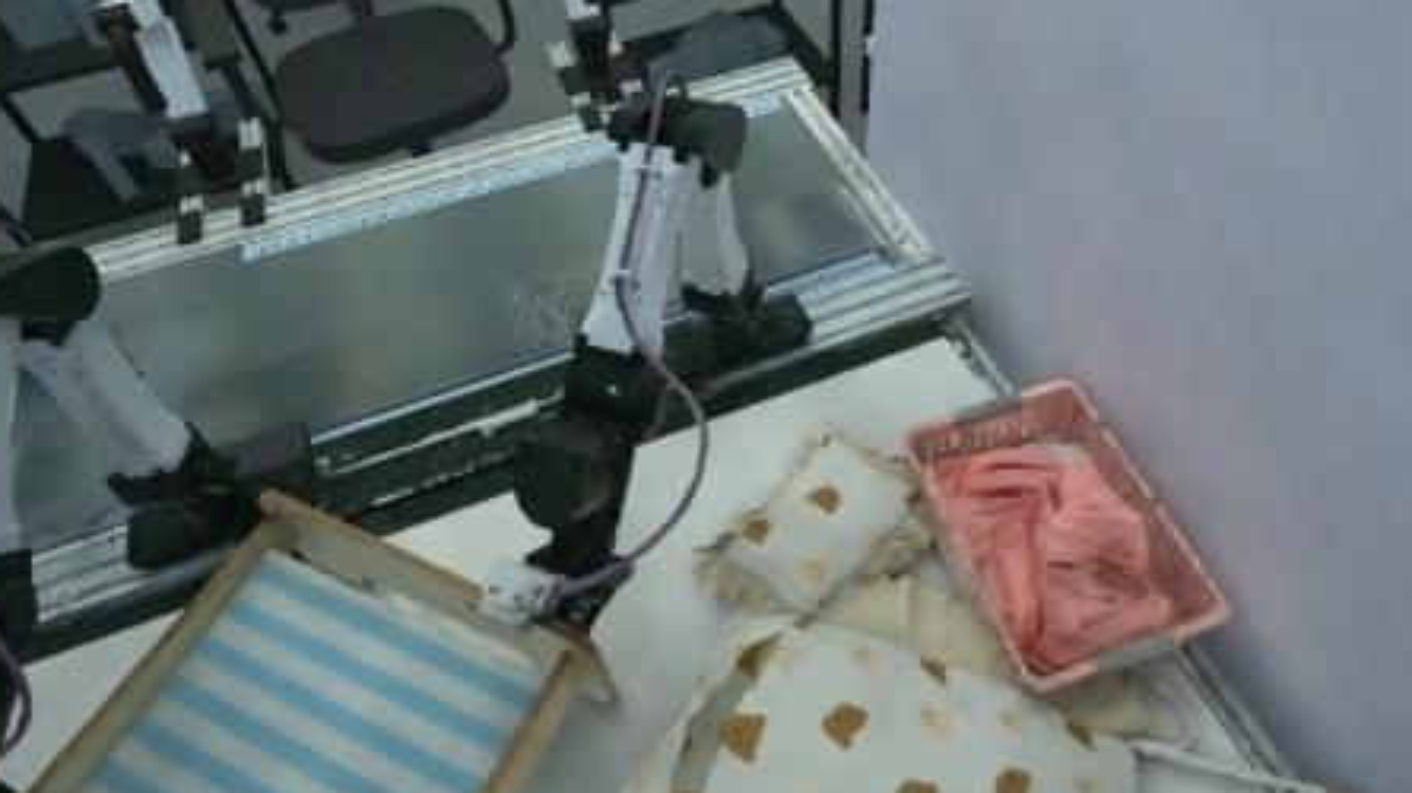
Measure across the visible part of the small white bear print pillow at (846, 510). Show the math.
Real size ≈ 23.6 cm
Opposite edges: (749, 608), (901, 456)
Size in the image = √((901 - 749)² + (608 - 456)²) = 215 px
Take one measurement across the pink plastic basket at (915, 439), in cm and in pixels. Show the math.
Real size ≈ 30.2 cm
Opposite edges: (975, 403), (1134, 662)
Size in the image = √((1134 - 975)² + (662 - 403)²) = 304 px
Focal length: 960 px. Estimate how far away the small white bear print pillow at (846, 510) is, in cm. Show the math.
Distance from the camera = focal length · real size / size in the image = 960 · 23.6 / 215 = 105.4 cm
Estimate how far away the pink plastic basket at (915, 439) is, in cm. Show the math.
Distance from the camera = focal length · real size / size in the image = 960 · 30.2 / 304 = 95.4 cm
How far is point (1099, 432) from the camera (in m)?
1.039
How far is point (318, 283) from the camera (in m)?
1.328
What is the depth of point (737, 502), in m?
1.082
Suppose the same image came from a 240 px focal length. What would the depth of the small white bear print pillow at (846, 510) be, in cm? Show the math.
Distance from the camera = focal length · real size / size in the image = 240 · 23.6 / 215 = 26.3 cm
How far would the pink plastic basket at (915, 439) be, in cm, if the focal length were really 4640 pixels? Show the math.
Distance from the camera = focal length · real size / size in the image = 4640 · 30.2 / 304 = 460.9 cm
